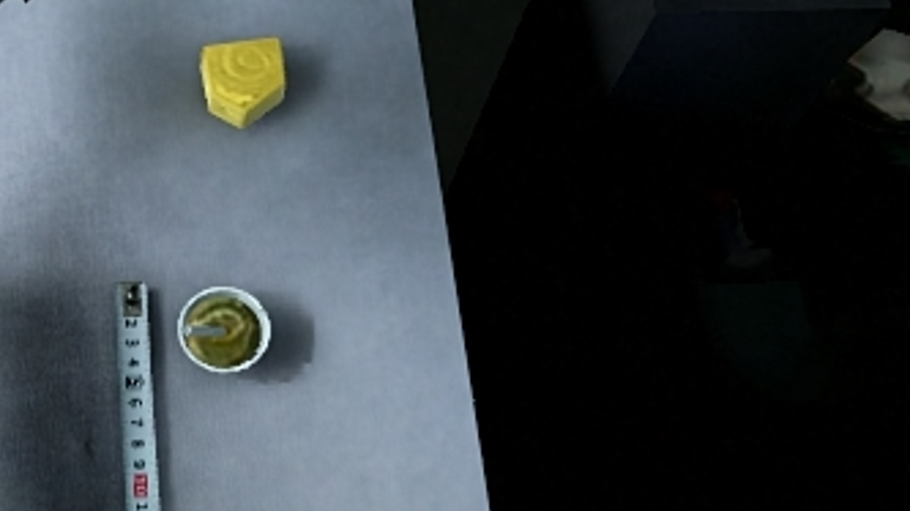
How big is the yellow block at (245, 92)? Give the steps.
Actual span ≈ 4.4 cm
Edge pixels: (239, 41), (249, 122)
Span in pixels = √((249 − 239)² + (122 − 41)²) = 82 px
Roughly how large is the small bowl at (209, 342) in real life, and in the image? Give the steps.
Actual span ≈ 4.1 cm
Edge pixels: (224, 287), (224, 370)
Span in pixels = 370 − 287 = 83 px
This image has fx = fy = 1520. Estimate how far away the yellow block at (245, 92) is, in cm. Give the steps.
Distance from the camera = focal length × actual span ÷ span in pixels = 1520 × 4.4 ÷ 82 = 81.6 cm
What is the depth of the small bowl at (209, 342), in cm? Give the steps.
Distance from the camera = focal length × actual span ÷ span in pixels = 1520 × 4.1 ÷ 83 = 75.1 cm
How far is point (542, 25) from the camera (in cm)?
104.2
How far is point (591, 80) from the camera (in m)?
0.948
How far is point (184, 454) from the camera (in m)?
0.706
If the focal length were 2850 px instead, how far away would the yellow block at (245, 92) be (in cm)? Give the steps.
Distance from the camera = focal length × actual span ÷ span in pixels = 2850 × 4.4 ÷ 82 = 152.9 cm
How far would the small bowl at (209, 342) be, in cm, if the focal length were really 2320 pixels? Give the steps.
Distance from the camera = focal length × actual span ÷ span in pixels = 2320 × 4.1 ÷ 83 = 114.6 cm
